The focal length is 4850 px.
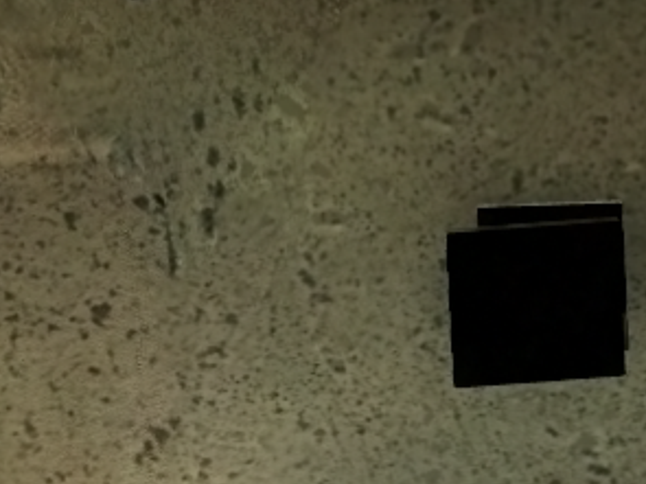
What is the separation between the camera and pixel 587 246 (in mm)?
3313

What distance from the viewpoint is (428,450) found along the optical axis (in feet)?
11.074

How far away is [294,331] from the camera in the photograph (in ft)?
10.967

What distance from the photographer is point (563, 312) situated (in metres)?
3.328

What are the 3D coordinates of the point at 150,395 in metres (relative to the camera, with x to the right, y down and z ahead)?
(-0.120, 0.106, 3.353)

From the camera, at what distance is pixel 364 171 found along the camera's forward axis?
130.22 inches

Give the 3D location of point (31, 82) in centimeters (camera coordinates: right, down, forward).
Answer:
(-19.6, -10.8, 327.6)

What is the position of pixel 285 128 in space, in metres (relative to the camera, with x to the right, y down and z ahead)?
(-0.025, -0.077, 3.295)

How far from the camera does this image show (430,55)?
3.283m

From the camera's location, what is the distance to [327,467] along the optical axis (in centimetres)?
337.6

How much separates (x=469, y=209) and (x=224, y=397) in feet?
0.708

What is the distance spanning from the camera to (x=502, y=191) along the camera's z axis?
331.7cm

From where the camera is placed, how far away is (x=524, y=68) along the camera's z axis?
3.289 meters
